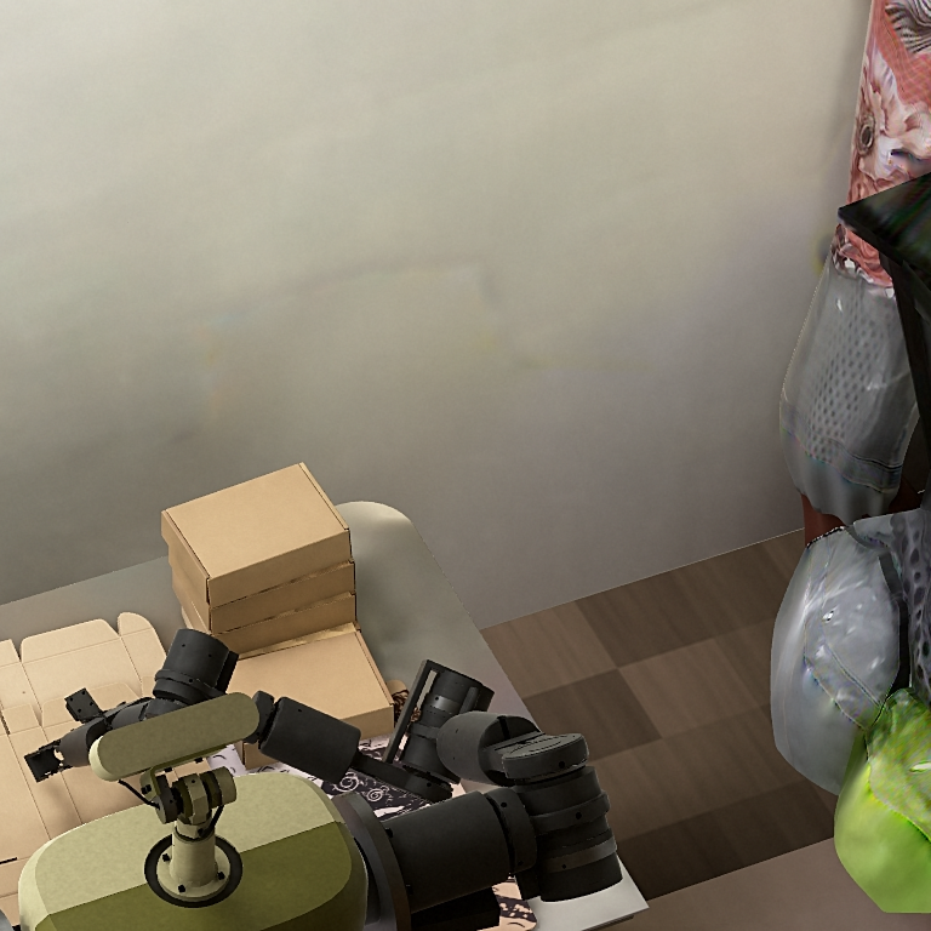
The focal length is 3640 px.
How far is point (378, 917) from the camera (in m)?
3.485
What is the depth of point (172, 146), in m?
4.419
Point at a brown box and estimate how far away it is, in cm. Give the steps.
Location: (283, 548)
Endpoints: (179, 562), (334, 506)
Size in the image = √((334 - 179)² + (562 - 506)²) = 165 px
Real size ≈ 19.5 cm
Distance from the camera = focal length × real size / size in the image = 3640 × 19.5 / 165 = 430.2 cm
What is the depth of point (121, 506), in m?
4.827
